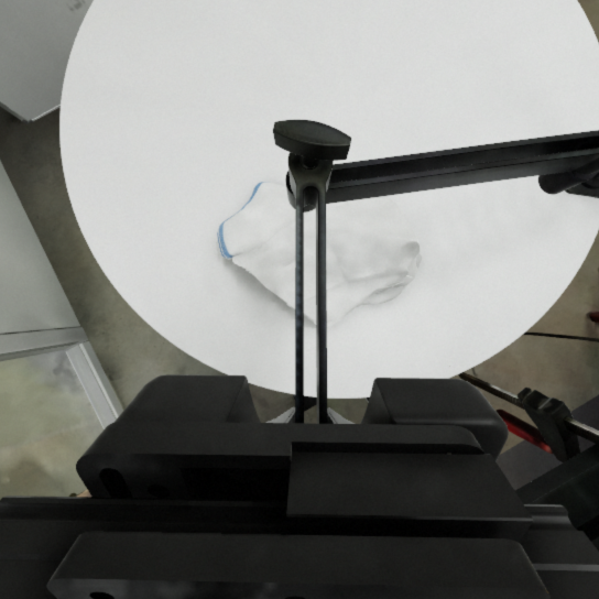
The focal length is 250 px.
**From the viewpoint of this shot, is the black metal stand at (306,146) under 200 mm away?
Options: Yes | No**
Yes

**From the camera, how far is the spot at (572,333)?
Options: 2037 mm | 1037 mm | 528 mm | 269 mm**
1037 mm

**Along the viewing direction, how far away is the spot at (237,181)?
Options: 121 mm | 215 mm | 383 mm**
383 mm

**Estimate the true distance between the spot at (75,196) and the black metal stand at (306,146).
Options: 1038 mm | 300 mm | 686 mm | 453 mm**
453 mm

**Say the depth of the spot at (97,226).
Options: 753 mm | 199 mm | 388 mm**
388 mm

